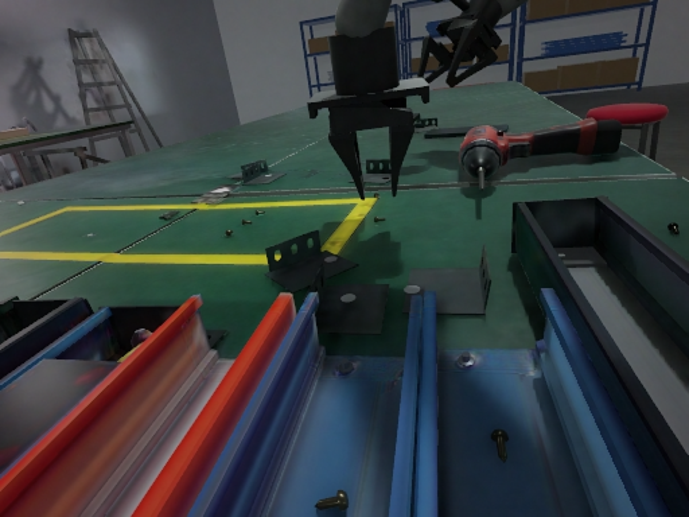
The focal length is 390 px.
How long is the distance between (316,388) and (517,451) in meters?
0.097

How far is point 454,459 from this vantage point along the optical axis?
159mm

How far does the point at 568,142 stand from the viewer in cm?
52.5

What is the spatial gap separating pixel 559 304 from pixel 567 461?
2.55 inches

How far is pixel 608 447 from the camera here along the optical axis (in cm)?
11.8

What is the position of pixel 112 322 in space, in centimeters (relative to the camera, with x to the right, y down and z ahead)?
(-14.5, 4.0, 24.4)

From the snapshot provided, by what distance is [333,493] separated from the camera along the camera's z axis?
6.00 inches

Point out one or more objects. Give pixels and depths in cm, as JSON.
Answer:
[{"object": "red stool", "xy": [647, 111], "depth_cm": 165.0}, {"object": "red cordless drill", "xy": [481, 152], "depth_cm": 46.8}, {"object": "black rail", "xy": [31, 331], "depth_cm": 20.3}]

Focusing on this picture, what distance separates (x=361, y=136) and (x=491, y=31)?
0.437m

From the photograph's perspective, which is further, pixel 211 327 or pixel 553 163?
pixel 553 163

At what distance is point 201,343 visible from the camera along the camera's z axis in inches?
8.94

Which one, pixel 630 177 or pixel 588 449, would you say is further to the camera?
pixel 630 177

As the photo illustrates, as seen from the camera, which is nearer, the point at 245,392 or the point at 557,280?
the point at 245,392

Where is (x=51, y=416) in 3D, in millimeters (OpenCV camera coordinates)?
(-120, 65, 160)

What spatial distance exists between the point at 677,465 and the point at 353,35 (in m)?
0.313

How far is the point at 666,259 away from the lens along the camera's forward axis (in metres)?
0.197

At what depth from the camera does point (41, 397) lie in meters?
0.172

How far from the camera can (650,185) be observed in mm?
418
